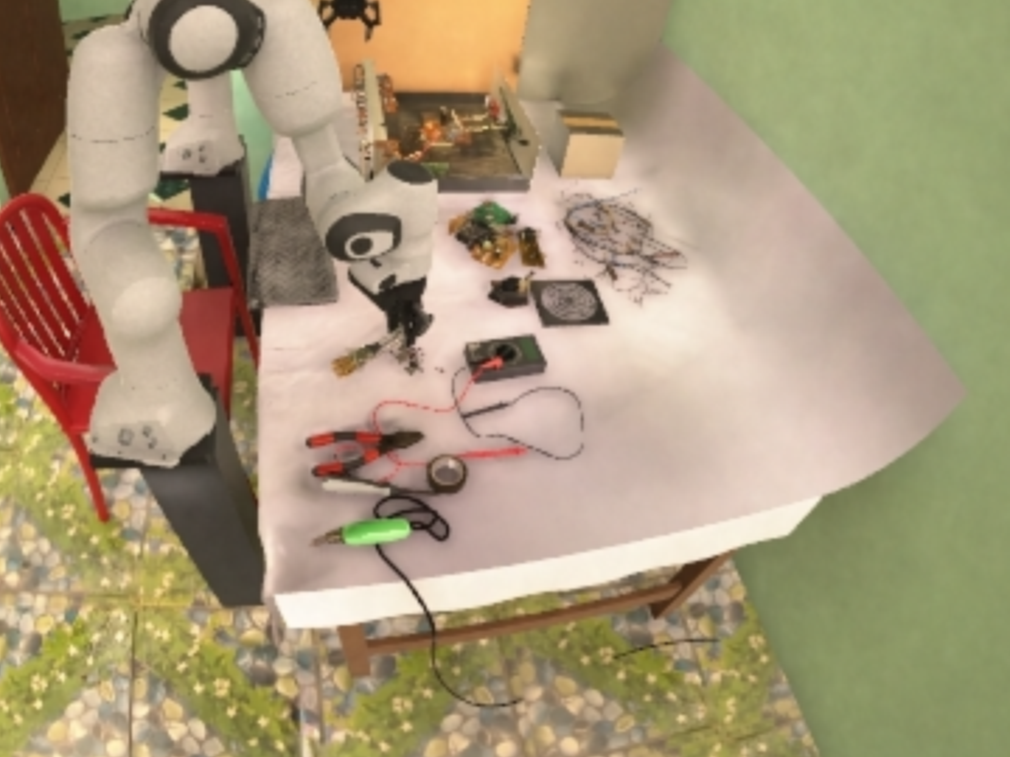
farther from lens, the red handled pliers or the cardboard box: cardboard box
width of the cardboard box (centimeters): 18
depth of the green soldering iron (centimeters): 87
